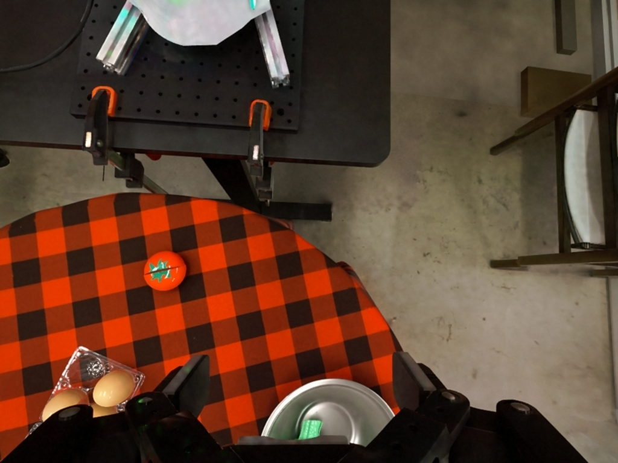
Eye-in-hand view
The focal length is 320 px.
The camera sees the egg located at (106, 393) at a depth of 0.424 meters.
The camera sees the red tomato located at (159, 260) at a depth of 0.475 meters.
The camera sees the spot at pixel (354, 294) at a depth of 0.534 meters.
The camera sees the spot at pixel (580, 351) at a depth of 1.310 meters.
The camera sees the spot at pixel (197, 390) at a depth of 0.132 meters.
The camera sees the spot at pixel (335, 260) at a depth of 1.291 meters.
